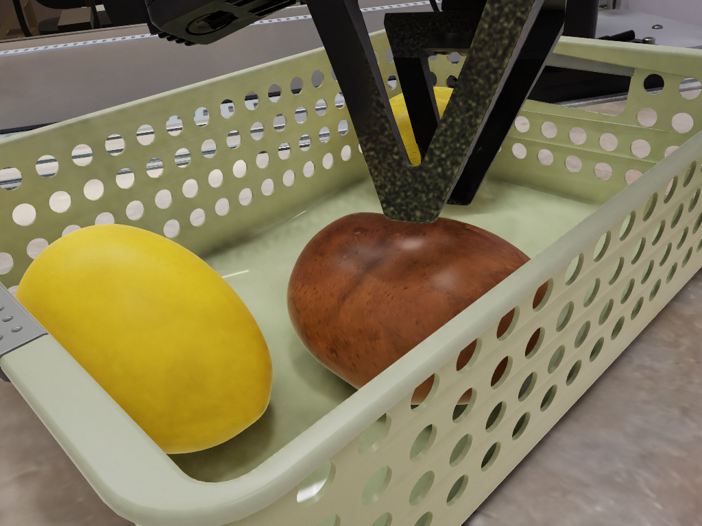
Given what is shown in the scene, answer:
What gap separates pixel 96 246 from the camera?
0.18m

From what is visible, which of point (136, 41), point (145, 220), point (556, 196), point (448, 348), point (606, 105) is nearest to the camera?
point (448, 348)

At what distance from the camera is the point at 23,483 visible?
202 millimetres

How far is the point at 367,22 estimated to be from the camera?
2.658 ft

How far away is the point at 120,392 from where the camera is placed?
162mm

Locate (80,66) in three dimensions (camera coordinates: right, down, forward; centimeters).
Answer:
(-31.3, -22.8, 71.5)

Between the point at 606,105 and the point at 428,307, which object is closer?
the point at 428,307

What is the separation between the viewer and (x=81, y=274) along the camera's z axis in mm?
170

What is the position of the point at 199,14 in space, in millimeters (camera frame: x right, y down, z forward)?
(-52, -86, 212)

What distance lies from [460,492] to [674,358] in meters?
0.12

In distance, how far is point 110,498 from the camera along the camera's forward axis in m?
0.09

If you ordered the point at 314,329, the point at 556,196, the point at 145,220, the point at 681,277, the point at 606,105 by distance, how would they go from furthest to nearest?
1. the point at 606,105
2. the point at 556,196
3. the point at 145,220
4. the point at 681,277
5. the point at 314,329

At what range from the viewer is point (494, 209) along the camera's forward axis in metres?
0.32

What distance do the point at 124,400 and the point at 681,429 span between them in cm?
17.3

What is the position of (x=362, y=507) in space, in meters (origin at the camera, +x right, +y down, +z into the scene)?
(0.002, 0.049, 0.124)

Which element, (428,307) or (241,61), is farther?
(241,61)

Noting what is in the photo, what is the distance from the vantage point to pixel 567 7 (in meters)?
0.46

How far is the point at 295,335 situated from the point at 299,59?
15.9cm

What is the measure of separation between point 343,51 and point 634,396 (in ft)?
0.50

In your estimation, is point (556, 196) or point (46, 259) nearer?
point (46, 259)

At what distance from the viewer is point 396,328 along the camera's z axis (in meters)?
0.18

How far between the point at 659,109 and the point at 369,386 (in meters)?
0.25

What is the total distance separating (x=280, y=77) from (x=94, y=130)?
10.1cm
